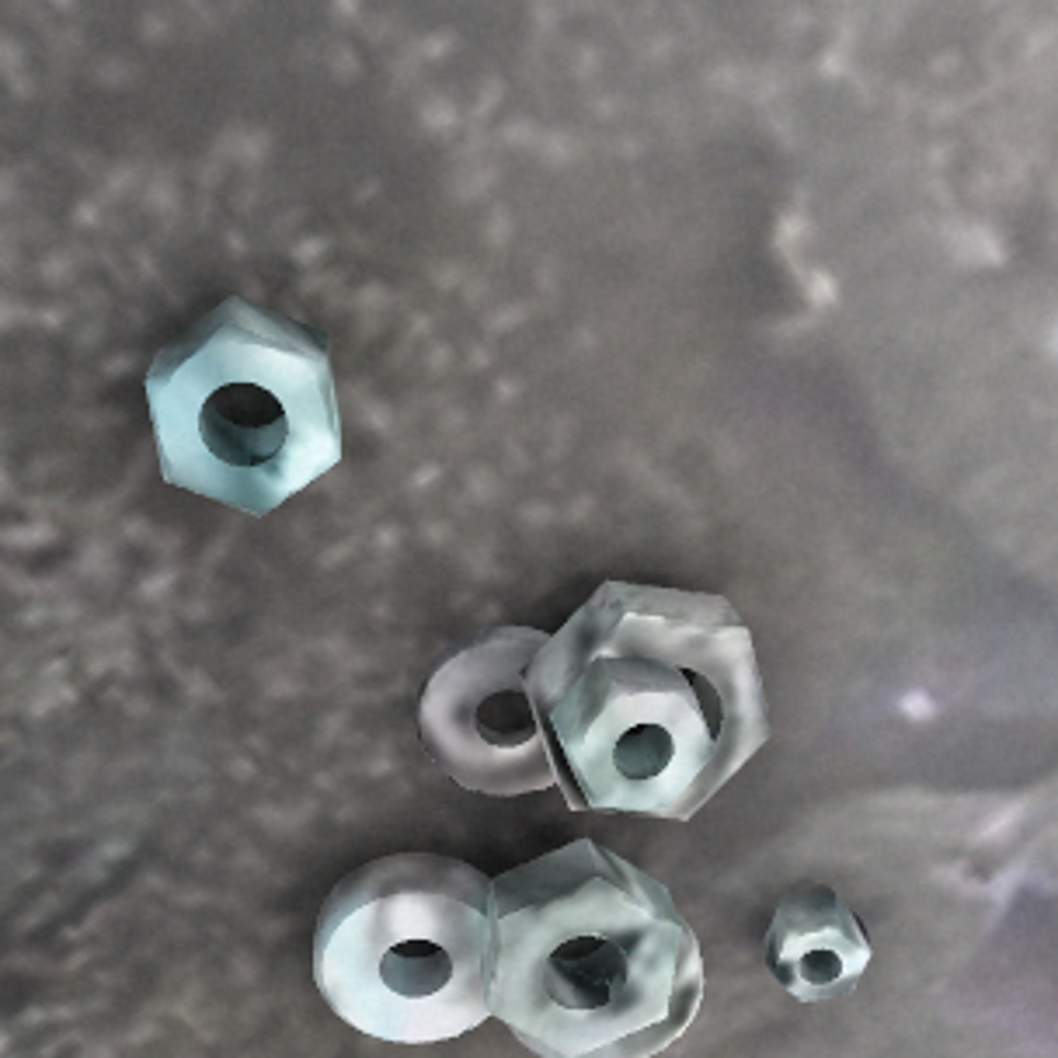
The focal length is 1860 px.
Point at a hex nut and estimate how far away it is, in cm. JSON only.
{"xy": [541, 993], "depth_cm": 19.1}
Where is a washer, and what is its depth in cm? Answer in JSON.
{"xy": [426, 878], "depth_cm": 19.5}
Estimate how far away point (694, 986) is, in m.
0.205
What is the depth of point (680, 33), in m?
0.162
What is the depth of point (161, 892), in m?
0.202
